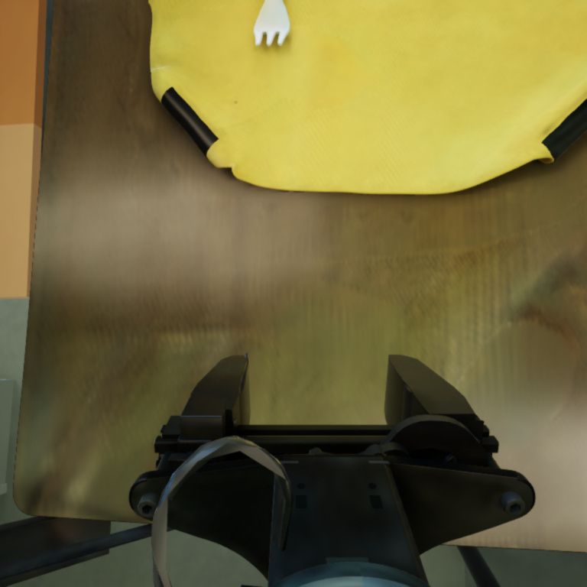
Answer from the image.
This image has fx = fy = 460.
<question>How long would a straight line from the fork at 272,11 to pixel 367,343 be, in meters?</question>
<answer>~0.214 m</answer>
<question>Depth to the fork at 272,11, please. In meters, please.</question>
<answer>~0.288 m</answer>
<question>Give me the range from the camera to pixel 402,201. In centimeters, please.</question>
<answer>~26.8 cm</answer>
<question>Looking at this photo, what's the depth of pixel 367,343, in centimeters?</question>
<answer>~26.1 cm</answer>
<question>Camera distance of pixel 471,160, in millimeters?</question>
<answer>~260 mm</answer>
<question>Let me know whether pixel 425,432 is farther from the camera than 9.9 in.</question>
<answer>Nope</answer>
